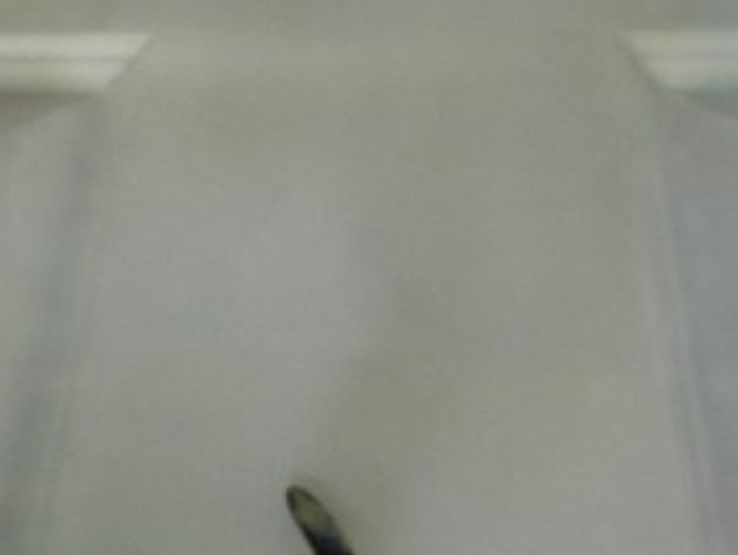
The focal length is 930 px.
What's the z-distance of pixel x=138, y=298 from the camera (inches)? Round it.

12 inches

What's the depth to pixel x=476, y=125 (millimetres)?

322 millimetres

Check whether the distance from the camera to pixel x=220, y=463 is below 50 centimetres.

Yes

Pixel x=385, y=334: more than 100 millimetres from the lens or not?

Yes

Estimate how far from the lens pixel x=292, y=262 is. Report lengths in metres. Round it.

0.30 metres

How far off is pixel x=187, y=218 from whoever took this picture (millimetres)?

307 millimetres

